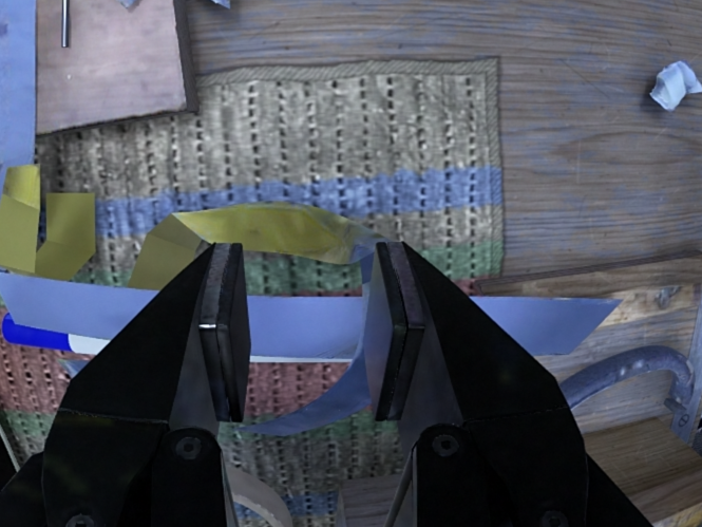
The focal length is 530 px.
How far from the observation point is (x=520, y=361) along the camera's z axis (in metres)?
0.071

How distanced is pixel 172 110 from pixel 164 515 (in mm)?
127

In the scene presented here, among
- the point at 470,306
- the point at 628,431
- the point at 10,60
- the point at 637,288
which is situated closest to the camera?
the point at 470,306

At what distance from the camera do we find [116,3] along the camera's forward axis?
135 mm

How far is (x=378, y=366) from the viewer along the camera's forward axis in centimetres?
9.2

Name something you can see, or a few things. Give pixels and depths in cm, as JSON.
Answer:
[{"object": "folded olive-yellow strip", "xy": [74, 223], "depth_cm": 17.3}, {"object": "long flat light-blue strip", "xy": [79, 306], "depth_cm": 14.4}, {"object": "grey-brown tape roll", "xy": [255, 497], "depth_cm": 20.0}]

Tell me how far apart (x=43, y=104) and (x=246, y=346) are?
0.109 m

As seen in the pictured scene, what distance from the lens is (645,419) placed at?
0.755 feet

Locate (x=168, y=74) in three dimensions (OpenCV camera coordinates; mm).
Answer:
(-54, -57, 144)

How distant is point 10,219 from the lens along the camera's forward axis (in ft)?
0.422

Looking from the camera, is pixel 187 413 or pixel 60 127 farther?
pixel 60 127

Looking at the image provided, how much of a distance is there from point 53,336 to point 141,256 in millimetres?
46

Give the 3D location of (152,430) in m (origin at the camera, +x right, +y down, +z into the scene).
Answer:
(-0.023, 0.020, 0.057)

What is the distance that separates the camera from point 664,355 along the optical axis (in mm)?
209

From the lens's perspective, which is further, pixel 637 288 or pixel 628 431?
pixel 628 431

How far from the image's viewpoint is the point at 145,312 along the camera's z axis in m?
0.075

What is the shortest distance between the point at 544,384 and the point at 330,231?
91 millimetres

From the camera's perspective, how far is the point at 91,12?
13.5 centimetres
